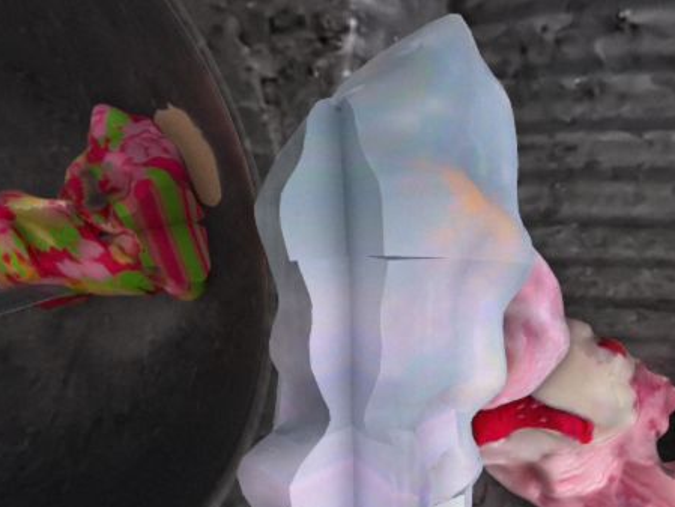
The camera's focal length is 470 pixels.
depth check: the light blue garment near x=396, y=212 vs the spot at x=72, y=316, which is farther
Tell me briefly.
I'd go with the spot at x=72, y=316.
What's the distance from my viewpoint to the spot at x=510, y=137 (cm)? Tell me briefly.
The depth is 9cm.
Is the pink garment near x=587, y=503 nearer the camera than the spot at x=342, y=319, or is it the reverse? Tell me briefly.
Going with the spot at x=342, y=319.
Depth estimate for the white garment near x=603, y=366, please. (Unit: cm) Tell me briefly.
About 27cm from the camera.
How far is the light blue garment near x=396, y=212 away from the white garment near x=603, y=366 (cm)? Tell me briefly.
27cm
